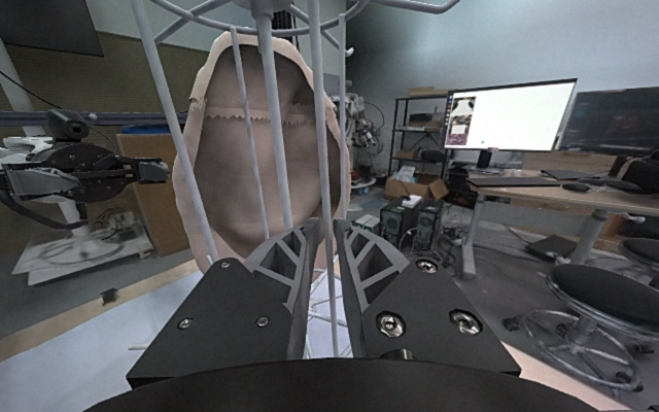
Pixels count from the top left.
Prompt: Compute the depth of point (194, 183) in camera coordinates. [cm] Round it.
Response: 10 cm

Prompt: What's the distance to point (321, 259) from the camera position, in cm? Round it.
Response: 29 cm

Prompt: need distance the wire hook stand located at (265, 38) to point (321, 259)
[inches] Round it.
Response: 9 in

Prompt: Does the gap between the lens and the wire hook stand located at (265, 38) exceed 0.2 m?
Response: no

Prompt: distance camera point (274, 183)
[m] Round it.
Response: 0.24 m

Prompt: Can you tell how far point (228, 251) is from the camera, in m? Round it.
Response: 0.24 m

